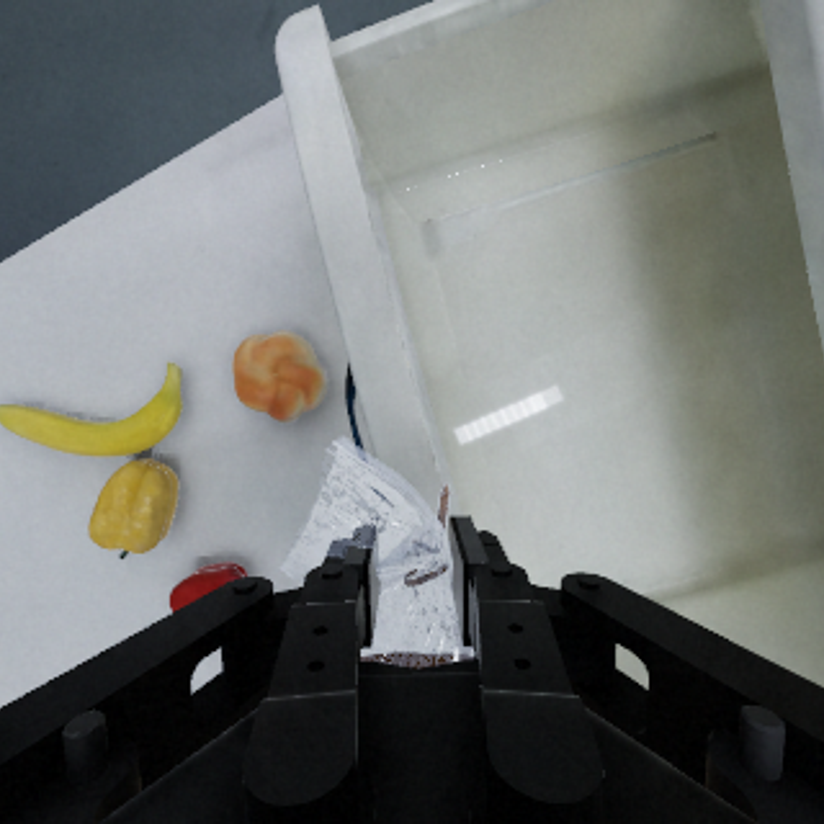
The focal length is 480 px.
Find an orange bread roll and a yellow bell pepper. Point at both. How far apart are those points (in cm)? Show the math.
Orange bread roll: pixel (276, 374), depth: about 47.6 cm
Yellow bell pepper: pixel (135, 518), depth: about 46.6 cm
Difference across the image: about 19.7 cm
Depth difference = 47.6 - 46.6 = 1.0 cm
Distance = sqrt(difference across the image^2 + depth difference^2) = sqrt(19.7^2 + 1.0^2) = 19.7 cm
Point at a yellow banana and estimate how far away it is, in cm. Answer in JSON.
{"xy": [93, 433], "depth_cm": 48.1}
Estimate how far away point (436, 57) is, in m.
0.218
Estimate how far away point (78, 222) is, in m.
0.498
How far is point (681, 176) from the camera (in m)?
0.326
